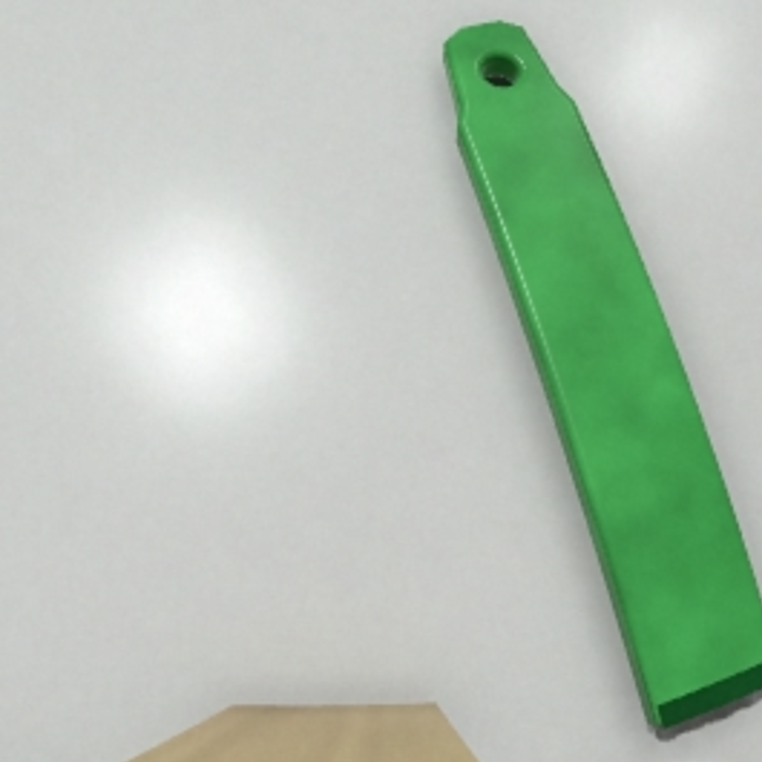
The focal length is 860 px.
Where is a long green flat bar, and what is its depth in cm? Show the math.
Location: (628, 455)
Edges: (540, 382), (672, 338)
Size in the image = √((672 - 540)² + (382 - 338)²) = 139 px
Actual size ≈ 3.4 cm
Depth = focal length · actual size / size in the image = 860 · 3.4 / 139 = 21.0 cm
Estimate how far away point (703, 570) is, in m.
0.183
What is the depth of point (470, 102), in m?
0.223
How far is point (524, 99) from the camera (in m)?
0.223
